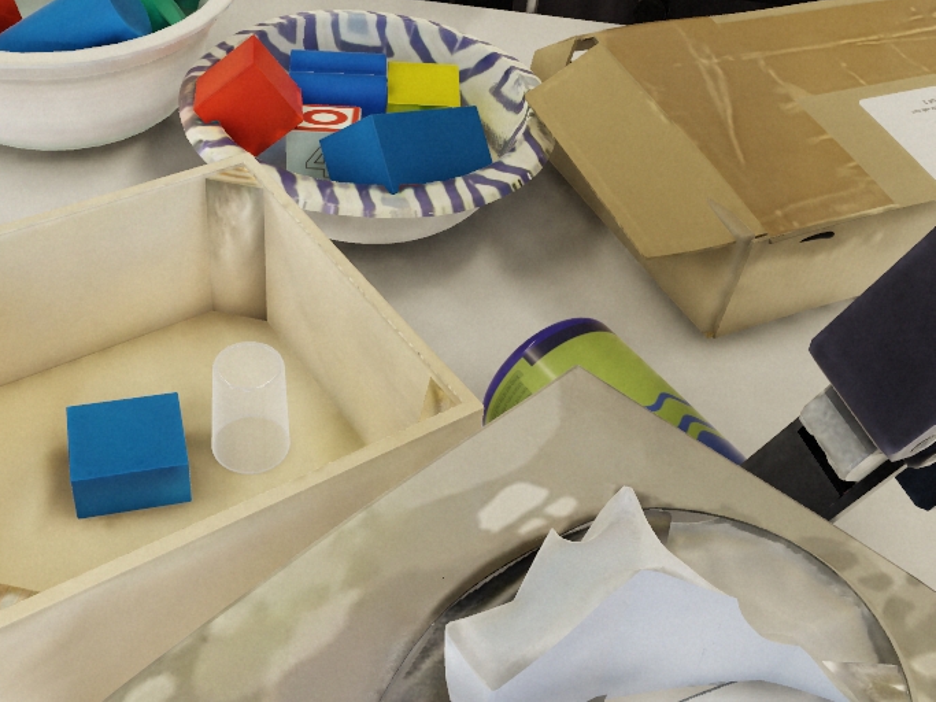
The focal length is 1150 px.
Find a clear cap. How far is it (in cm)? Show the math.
Position in the image: (248, 413)
Endpoints: (251, 341), (251, 474)
Size in the image = 474 - 341 = 133 px
True size: about 4.1 cm
Distance from the camera = focal length * true size / size in the image = 1150 * 4.1 / 133 = 35.5 cm
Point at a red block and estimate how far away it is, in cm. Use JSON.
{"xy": [265, 95], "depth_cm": 42.0}
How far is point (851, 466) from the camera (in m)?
0.230
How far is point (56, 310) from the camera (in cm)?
36.2
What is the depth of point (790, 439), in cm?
25.2
